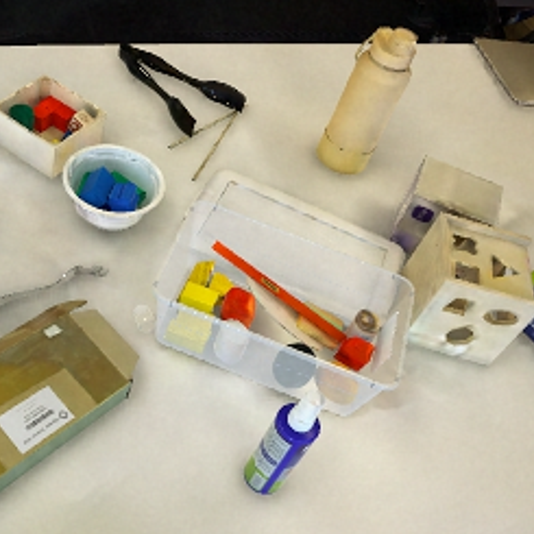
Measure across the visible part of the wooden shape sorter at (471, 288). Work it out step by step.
Real size ≈ 19.5 cm
Endpoints: (453, 355), (489, 226)
Apparent size = √((489 - 453)² + (355 - 226)²) = 134 px
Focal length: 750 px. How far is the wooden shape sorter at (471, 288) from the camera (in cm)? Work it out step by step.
Depth = focal length × real size / apparent size = 750 × 19.5 / 134 = 109.1 cm
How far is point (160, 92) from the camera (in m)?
1.339
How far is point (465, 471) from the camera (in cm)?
99.1
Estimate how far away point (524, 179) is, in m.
1.429
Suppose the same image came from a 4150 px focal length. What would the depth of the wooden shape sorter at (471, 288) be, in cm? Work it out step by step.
Depth = focal length × real size / apparent size = 4150 × 19.5 / 134 = 603.9 cm
